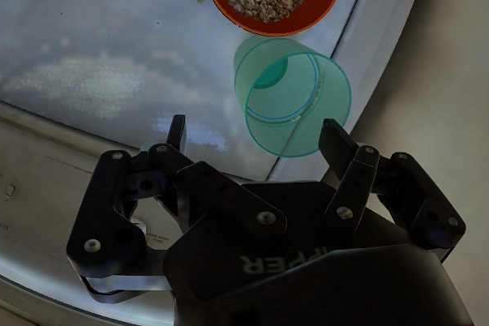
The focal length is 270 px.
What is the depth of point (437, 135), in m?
0.26
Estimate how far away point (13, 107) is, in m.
0.34
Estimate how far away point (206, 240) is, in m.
0.07
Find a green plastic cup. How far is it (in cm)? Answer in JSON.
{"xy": [292, 91], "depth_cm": 28.5}
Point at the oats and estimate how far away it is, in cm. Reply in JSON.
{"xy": [264, 14], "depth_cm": 23.7}
